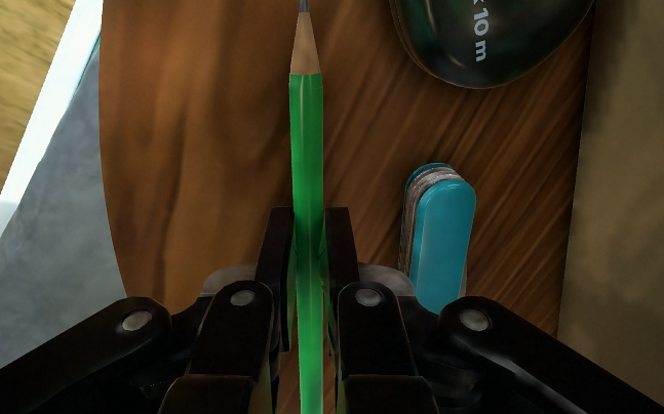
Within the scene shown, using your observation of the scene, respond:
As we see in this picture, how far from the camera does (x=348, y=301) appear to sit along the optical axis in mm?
76

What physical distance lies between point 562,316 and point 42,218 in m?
0.69

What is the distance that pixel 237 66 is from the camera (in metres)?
0.10

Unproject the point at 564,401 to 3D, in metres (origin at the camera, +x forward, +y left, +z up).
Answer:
(0.059, -0.033, -0.028)

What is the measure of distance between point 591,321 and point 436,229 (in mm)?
86

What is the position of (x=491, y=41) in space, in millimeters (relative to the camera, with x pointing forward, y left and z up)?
(94, -37, 39)

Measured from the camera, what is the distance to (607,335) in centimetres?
15.1

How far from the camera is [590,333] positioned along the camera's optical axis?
161 mm

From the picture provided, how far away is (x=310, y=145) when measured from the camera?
102mm

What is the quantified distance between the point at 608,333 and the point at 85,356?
0.17 m

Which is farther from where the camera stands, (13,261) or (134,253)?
(13,261)

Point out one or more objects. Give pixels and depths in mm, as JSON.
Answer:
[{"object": "green pencil", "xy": [306, 161], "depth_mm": 104}]

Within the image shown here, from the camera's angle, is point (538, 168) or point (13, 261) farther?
point (13, 261)

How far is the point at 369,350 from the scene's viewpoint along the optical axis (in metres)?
0.07

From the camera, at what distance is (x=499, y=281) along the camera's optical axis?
165 millimetres

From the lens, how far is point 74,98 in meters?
0.56

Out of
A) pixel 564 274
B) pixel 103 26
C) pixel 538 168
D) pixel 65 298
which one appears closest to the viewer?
pixel 103 26

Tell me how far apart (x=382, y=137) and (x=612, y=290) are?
0.10m
